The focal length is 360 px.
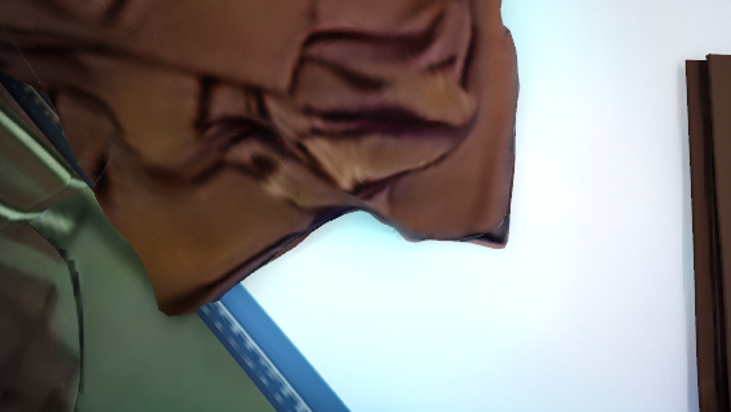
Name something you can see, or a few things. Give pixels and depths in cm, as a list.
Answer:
- long zipper strip [720,332]: 12.5 cm
- crumpled brown fabric [445,39]: 13.2 cm

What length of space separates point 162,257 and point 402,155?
0.121 meters

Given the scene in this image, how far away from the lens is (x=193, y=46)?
0.456 ft

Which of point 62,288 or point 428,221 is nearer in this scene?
point 428,221

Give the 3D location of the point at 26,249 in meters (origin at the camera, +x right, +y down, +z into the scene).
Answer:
(-0.191, 0.024, 0.222)

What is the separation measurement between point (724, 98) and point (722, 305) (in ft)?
0.270

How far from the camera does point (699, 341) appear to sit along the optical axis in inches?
5.05

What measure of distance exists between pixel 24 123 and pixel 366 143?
0.688ft

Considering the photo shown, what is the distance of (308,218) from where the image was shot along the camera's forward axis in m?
0.153

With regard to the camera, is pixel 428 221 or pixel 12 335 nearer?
pixel 428 221

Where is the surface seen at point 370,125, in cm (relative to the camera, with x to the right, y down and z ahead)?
(0.3, -3.1, 13.6)

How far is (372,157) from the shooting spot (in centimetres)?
13.7

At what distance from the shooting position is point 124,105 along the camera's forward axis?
0.160 meters

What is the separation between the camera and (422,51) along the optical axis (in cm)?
13.3

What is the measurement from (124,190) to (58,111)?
4.9 centimetres

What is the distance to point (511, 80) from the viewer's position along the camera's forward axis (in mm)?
144

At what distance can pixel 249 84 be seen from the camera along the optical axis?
0.471 feet
